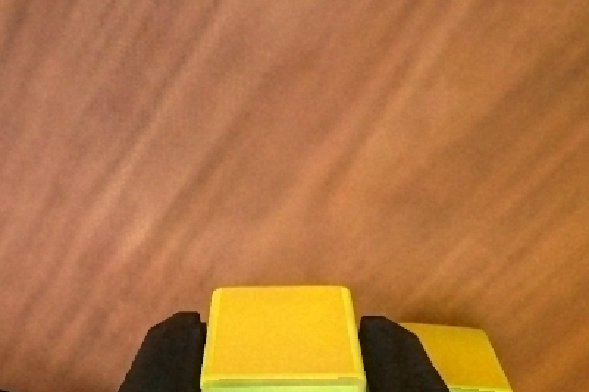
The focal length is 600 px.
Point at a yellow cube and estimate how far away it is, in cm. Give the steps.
Position in the image: (300, 379)
Edge pixels: (200, 385), (365, 385)
Apparent size = 365 − 200 = 165 px
Actual size ≈ 2.9 cm
Distance = focal length × actual size / apparent size = 600 × 2.9 / 165 = 10.5 cm
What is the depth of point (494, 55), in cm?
14.8
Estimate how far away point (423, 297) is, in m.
0.185
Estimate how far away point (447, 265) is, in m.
0.179
